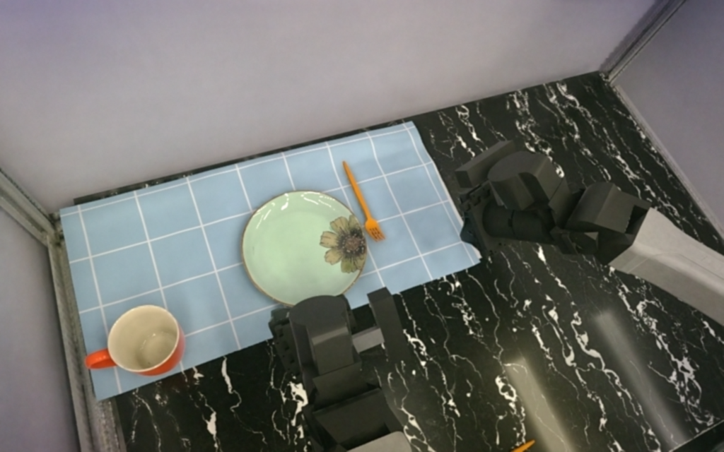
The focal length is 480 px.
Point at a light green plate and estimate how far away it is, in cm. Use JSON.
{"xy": [329, 256], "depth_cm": 77.7}
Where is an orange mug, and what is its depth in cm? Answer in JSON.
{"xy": [150, 344], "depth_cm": 67.7}
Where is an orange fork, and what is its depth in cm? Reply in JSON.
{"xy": [373, 224], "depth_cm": 82.0}
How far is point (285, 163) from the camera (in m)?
0.830
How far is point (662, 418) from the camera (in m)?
0.768
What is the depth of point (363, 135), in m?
0.880
